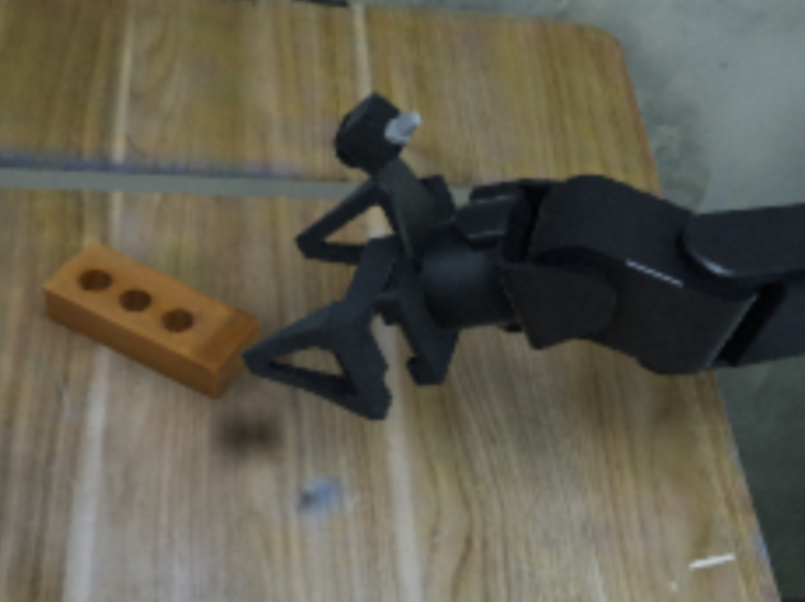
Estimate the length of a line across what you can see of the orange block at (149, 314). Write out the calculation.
Physical size ≈ 5.4 cm
Opposite edges: (129, 356), (168, 277)
Size in the image = √((168 − 129)² + (356 − 277)²) = 88 px
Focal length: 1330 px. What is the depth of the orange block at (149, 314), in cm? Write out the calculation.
Distance from the camera = focal length × physical size / size in the image = 1330 × 5.4 / 88 = 81.6 cm
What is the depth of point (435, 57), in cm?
104.0
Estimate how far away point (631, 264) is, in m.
0.632
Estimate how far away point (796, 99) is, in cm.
119.9
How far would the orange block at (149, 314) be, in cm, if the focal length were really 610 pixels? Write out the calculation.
Distance from the camera = focal length × physical size / size in the image = 610 × 5.4 / 88 = 37.4 cm
